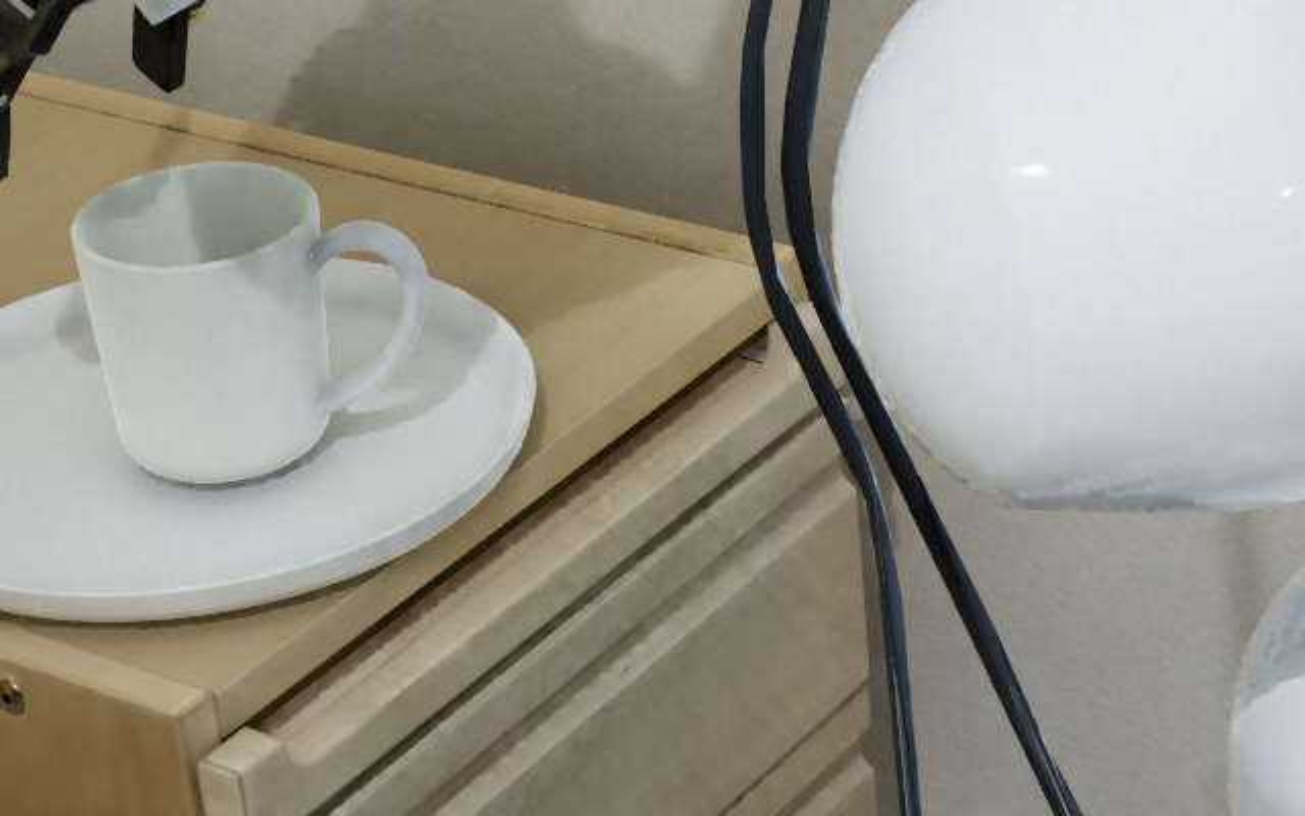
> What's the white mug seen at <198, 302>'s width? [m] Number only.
0.12
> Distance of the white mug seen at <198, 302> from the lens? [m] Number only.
1.43
